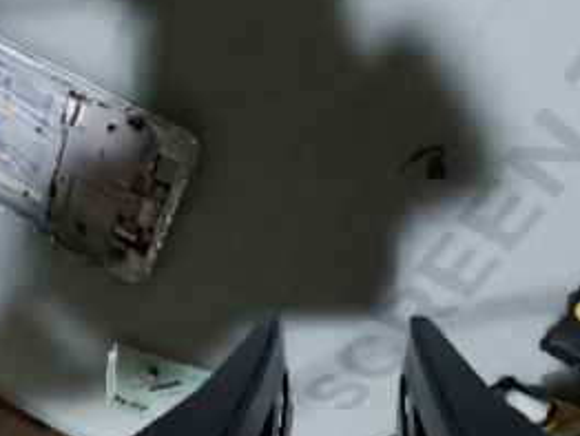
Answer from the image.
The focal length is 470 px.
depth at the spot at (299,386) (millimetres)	208
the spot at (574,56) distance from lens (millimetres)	124
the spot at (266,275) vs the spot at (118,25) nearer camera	spot at (118,25)
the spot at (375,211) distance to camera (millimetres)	158
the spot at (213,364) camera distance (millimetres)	205
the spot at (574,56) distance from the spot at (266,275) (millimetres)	132
